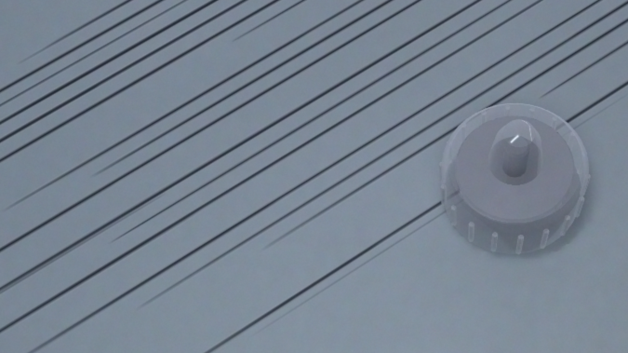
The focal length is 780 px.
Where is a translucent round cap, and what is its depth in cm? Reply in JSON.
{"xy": [491, 194], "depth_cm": 15.4}
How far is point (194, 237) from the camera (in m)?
0.170
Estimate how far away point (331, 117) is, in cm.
17.8
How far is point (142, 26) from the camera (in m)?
0.190
